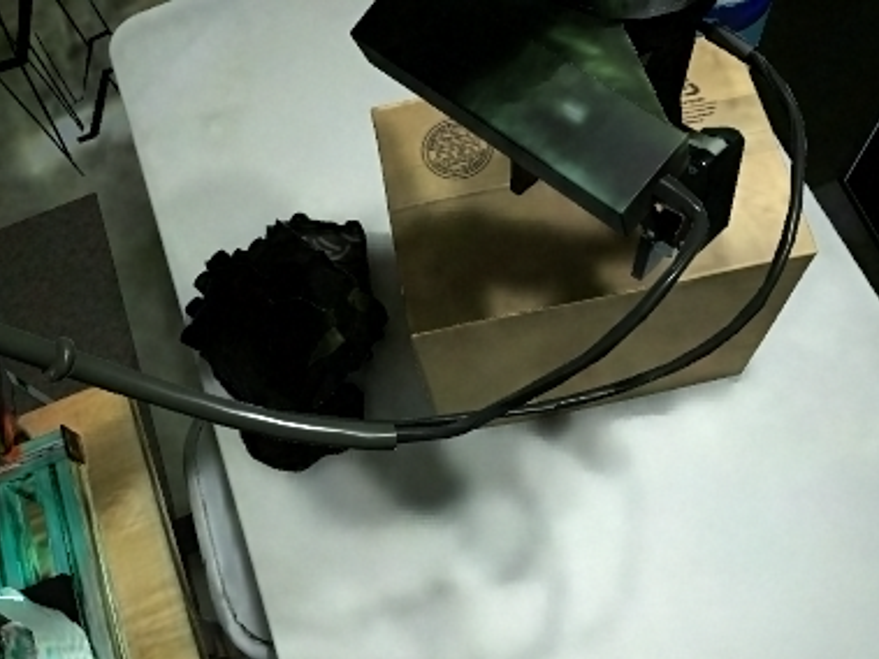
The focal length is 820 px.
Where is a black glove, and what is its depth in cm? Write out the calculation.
Position in the image: (286, 332)
Endpoints: (233, 387), (289, 299)
Size in pixels = √((289 - 233)² + (387 - 299)²) = 104 px
True size ≈ 9.5 cm
Depth = focal length × true size / size in pixels = 820 × 9.5 / 104 = 74.9 cm
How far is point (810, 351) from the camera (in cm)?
72.3
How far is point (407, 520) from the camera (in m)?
0.721
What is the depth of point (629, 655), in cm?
66.2
